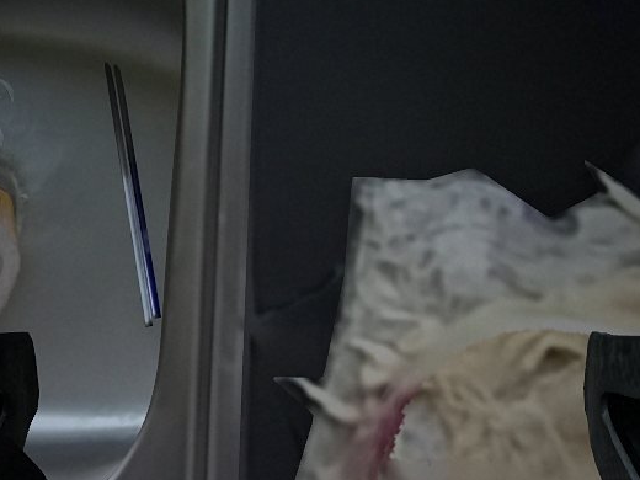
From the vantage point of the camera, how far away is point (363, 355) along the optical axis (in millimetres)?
208

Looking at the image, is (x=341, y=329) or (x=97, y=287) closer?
(x=341, y=329)

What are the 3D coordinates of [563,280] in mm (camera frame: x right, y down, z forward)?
(93, 15, 206)

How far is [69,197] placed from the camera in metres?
0.441

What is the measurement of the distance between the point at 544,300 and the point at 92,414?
333 millimetres

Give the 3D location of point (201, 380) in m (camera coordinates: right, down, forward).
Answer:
(-0.047, 0.056, 0.223)

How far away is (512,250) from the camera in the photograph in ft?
0.686

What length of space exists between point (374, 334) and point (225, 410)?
2.52 inches

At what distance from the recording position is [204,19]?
24.9 centimetres

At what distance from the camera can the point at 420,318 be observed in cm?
20.6

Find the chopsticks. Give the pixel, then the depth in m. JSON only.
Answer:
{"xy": [124, 166], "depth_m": 0.434}

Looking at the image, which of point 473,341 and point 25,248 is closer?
point 473,341

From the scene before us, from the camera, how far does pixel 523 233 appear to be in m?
0.211

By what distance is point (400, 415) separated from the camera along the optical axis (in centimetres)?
20.2

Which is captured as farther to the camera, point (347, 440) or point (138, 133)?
point (138, 133)

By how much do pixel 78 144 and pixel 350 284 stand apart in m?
0.322

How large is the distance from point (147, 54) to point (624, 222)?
0.370m

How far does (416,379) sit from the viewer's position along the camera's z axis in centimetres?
20.3
